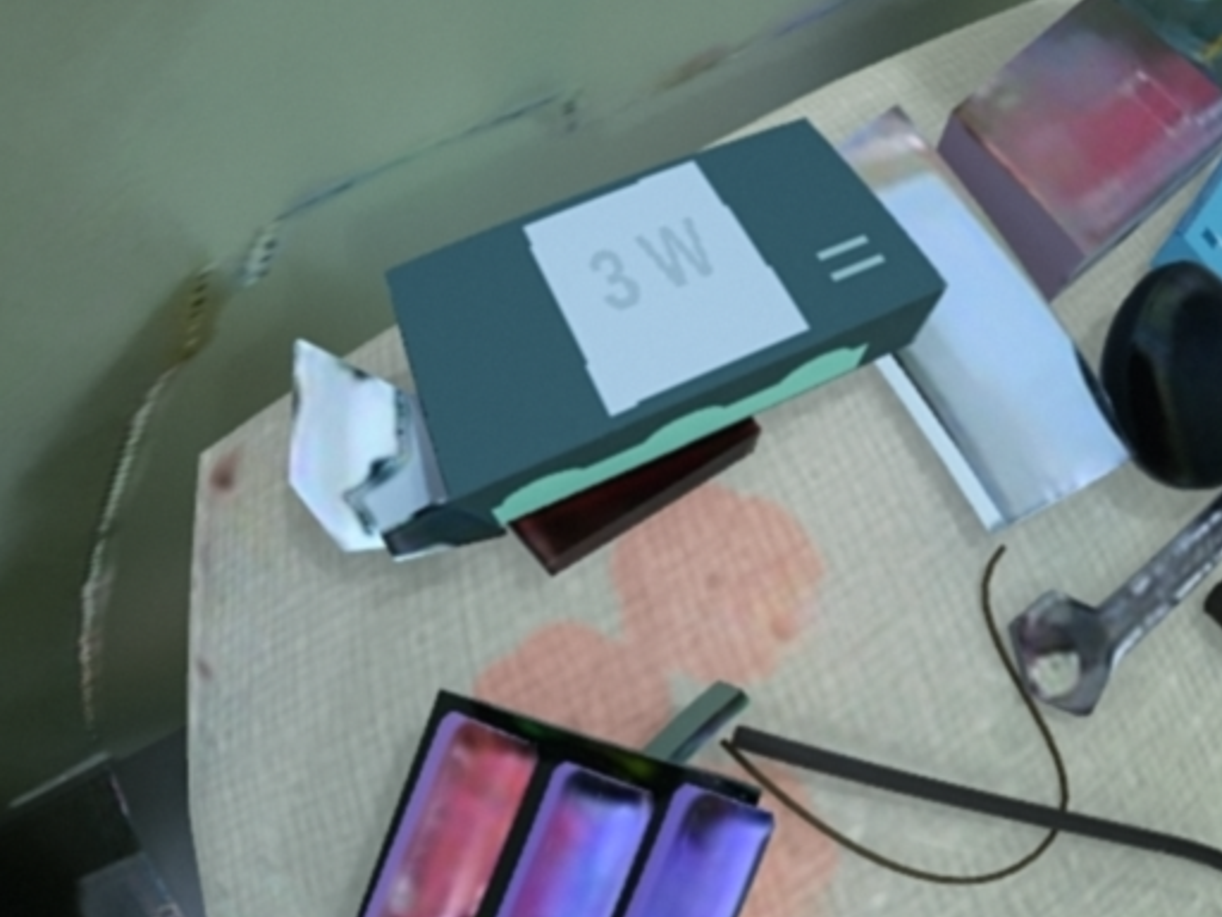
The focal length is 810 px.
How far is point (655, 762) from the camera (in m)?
0.124
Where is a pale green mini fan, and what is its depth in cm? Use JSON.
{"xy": [1196, 17], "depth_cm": 18.7}
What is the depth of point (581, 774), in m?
0.120
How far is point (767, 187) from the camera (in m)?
0.161
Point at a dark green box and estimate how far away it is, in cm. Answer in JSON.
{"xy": [576, 368], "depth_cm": 15.0}
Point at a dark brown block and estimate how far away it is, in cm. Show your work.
Pixel: (657, 478)
Opposite edges: (527, 550), (761, 434)
Apparent size = √((761 − 527)² + (550 − 434)²) = 261 px
True size ≈ 5.6 cm
Distance = focal length × true size ÷ apparent size = 810 × 5.6 ÷ 261 = 17.4 cm
